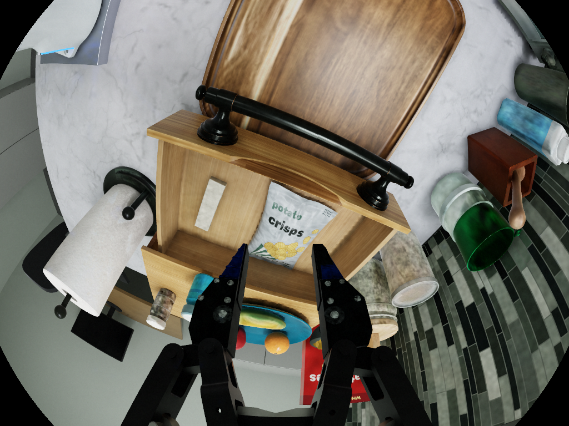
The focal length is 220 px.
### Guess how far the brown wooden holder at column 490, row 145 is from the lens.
Approximately 23.7 centimeters.

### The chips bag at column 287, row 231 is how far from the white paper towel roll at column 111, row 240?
Approximately 34.0 centimeters.

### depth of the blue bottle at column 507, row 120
Approximately 21.8 centimeters.

